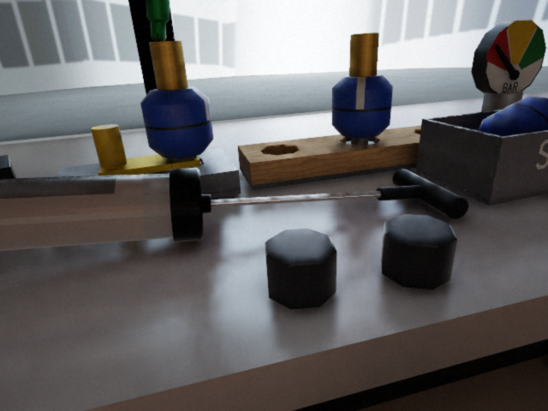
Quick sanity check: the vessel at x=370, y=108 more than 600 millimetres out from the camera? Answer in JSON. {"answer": false}
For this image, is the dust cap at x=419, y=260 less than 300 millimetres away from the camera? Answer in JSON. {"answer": true}
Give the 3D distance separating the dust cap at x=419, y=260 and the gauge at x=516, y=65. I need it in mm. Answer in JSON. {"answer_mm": 261}
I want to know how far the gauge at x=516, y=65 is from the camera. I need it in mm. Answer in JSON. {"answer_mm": 303}
